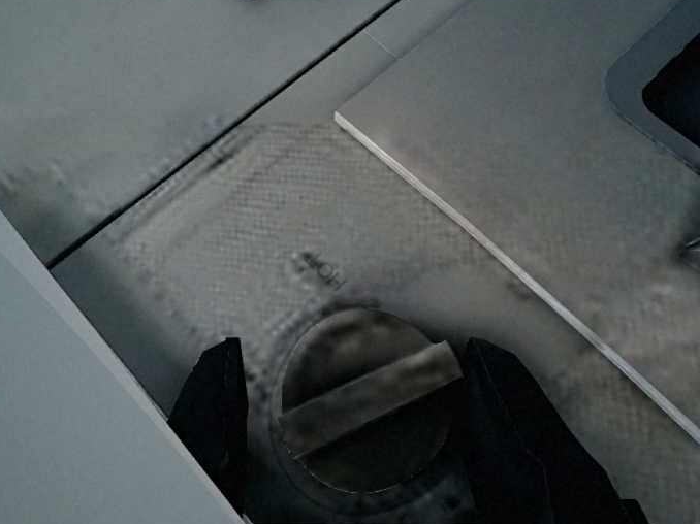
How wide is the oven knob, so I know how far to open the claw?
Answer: 39 millimeters
